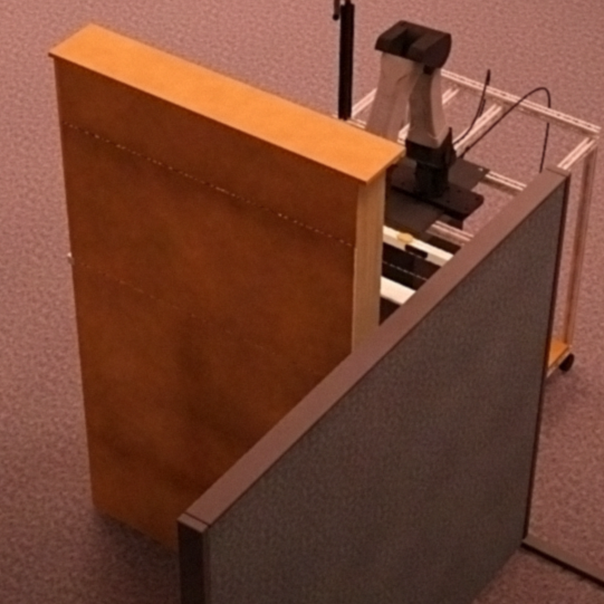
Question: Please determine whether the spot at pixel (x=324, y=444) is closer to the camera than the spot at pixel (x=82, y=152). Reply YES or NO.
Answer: YES

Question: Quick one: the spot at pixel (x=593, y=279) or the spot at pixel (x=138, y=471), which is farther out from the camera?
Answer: the spot at pixel (x=593, y=279)

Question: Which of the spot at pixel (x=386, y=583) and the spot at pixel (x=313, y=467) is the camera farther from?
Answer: the spot at pixel (x=386, y=583)

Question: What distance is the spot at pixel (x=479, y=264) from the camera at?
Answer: ~3.05 metres

